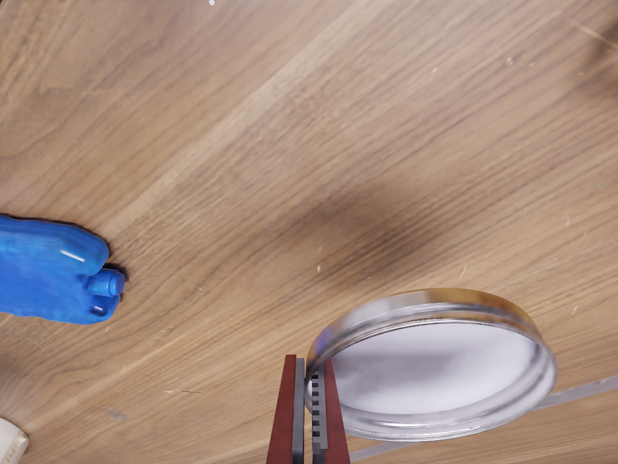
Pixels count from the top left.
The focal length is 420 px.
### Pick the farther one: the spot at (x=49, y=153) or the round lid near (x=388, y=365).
The spot at (x=49, y=153)

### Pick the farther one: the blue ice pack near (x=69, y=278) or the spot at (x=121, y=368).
The spot at (x=121, y=368)

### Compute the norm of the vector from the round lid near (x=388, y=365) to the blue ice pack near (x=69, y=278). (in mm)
232 mm

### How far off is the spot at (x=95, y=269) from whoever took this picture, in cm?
28.5 cm

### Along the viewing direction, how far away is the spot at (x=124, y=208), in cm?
27.7 cm

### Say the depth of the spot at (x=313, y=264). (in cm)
29.4 cm

